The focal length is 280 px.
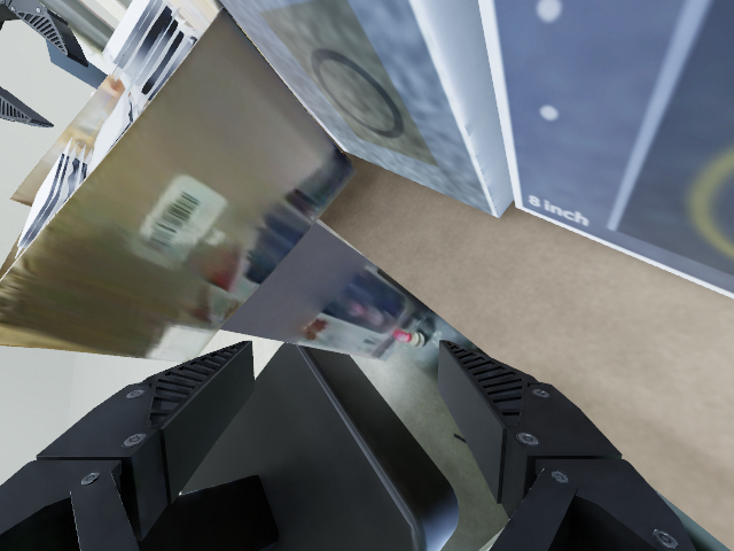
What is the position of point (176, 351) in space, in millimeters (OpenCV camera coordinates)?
(-270, 107, 386)

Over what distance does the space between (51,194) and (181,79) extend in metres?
0.238

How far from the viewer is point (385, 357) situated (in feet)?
3.093

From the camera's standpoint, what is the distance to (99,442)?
2.82 inches

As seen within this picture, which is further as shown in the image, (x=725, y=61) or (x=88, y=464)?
(x=725, y=61)

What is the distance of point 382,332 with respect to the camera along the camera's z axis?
83.3 cm

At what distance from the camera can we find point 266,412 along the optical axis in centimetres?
75.1

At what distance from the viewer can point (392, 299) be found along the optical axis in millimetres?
766

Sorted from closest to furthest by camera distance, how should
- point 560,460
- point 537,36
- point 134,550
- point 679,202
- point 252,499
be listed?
point 134,550
point 560,460
point 537,36
point 679,202
point 252,499

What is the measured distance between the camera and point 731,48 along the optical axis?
92 mm

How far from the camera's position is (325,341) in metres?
0.686

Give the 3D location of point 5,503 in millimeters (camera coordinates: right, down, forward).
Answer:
(-74, 46, 55)

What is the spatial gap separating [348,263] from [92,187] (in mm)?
405

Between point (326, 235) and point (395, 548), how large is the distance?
0.566 metres

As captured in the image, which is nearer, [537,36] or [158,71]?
[537,36]

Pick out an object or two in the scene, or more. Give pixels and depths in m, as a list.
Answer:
- brown cardboard box (217, 183): 0.282 m

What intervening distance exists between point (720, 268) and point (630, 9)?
0.168 m

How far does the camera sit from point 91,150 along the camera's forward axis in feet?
1.426
